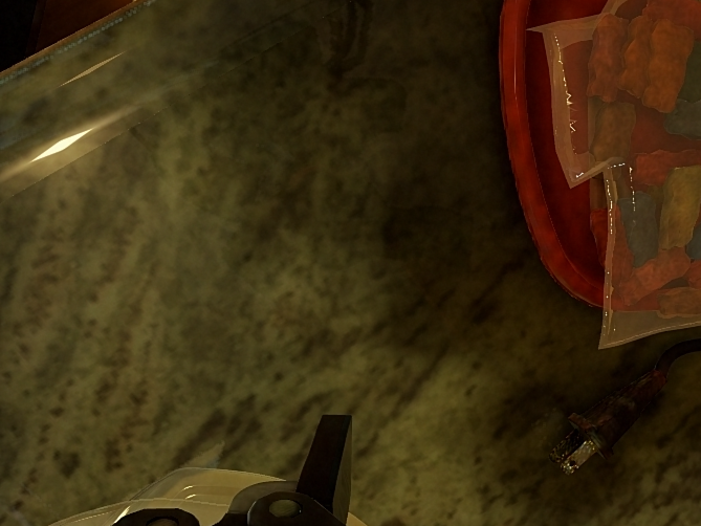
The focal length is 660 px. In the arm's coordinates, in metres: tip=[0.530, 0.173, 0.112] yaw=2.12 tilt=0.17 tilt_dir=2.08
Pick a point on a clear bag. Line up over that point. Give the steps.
Clear bag: pixel (696, 89)
Where the gripper would land: (435, 313)
Gap right in the picture: about 0.085 m
Gap up in the picture: about 0.089 m
Picture right, in the arm's axes = (cos(yaw), sin(yaw)) = (cos(2.12), sin(2.12)) = (-0.522, 0.853)
Picture up, in the arm's axes = (-sin(yaw), cos(yaw)) = (-0.853, -0.522)
Move = gap right * picture right + gap up * picture up = 0.085 * (-0.522, 0.853) + 0.089 * (-0.853, -0.522) = (-0.120, 0.026) m
New position = tip + move = (0.530, 0.173) + (-0.120, 0.026) = (0.410, 0.199) m
Length of the move = sqrt((-0.120)^2 + 0.026^2) = 0.123 m
Lined up already (within 0.02 m)? 0.123 >= 0.02, so no
